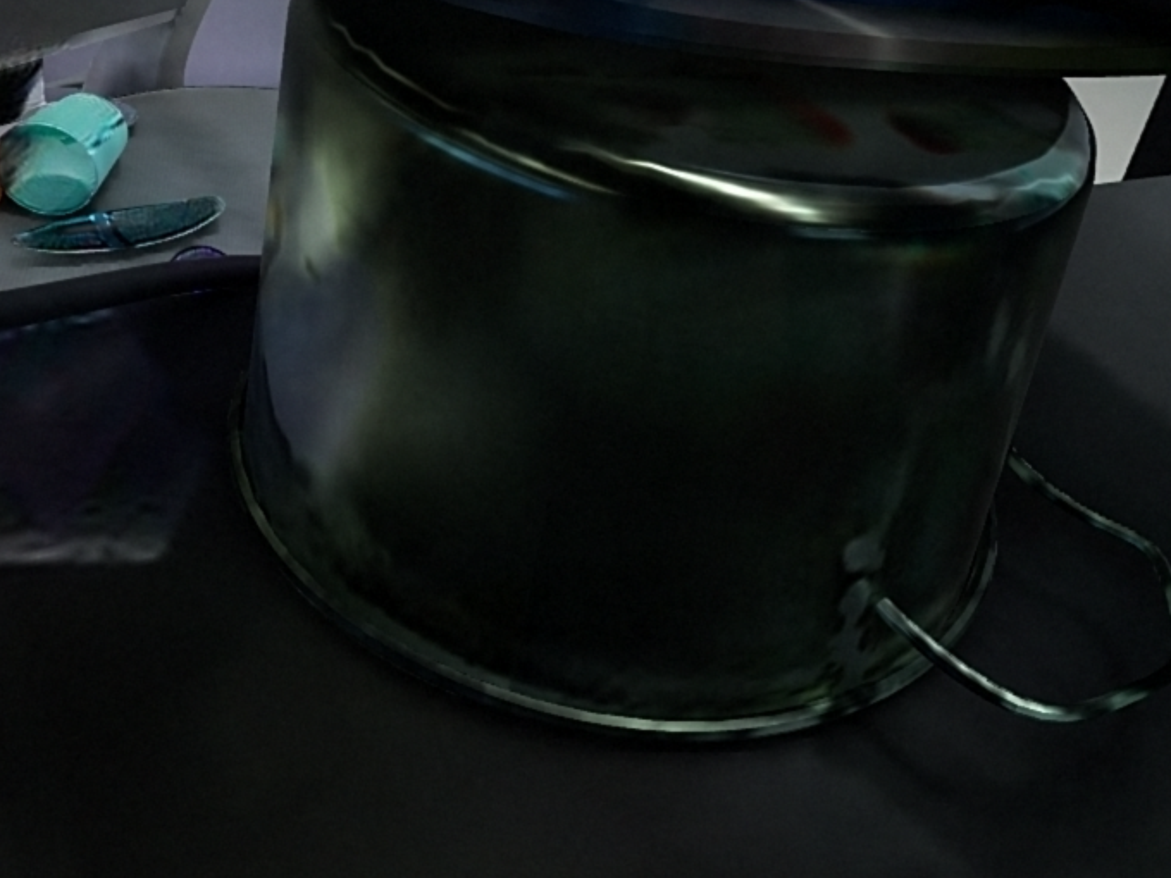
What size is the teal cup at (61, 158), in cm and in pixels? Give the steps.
Physical size ≈ 7.3 cm
Endpoints: (4, 190), (125, 123)
Size in pixels = √((125 - 4)² + (190 - 123)²) = 138 px
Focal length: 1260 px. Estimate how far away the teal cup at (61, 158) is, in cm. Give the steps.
Depth = focal length · physical size / size in pixels = 1260 · 7.3 / 138 = 66.7 cm
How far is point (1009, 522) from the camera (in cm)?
16.6
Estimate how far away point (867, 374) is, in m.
0.108
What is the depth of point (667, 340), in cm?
10.2
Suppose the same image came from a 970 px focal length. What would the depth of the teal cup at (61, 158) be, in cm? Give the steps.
Depth = focal length · physical size / size in pixels = 970 · 7.3 / 138 = 51.3 cm
